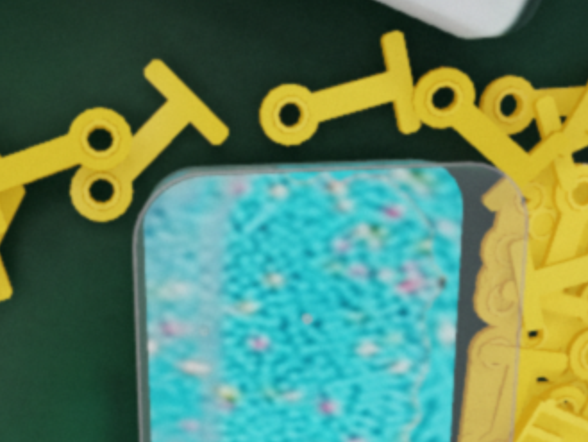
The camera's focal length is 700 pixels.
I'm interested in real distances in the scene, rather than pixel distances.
Kindly provide the distance between the spot at pixel 547,376 and the spot at pixel 529,294. Approximately 39 mm.
Need depth of the spot at pixel 336,330 from the camera. Approximately 245 mm.
Which is farther away in this picture, the spot at pixel 563,330 or the spot at pixel 192,263? The spot at pixel 563,330.
At what distance from the camera does the spot at pixel 529,294 appear? Approximately 264 mm.
Please compute the straight-line distance between the spot at pixel 563,330 and the spot at pixel 349,296. Approximately 90 mm.
What's the distance between the spot at pixel 192,263 and the spot at pixel 229,410? Approximately 54 mm.
Estimate depth: the spot at pixel 349,296. Approximately 244 mm.
For this image, determine the depth of the spot at pixel 229,410. Approximately 241 mm.
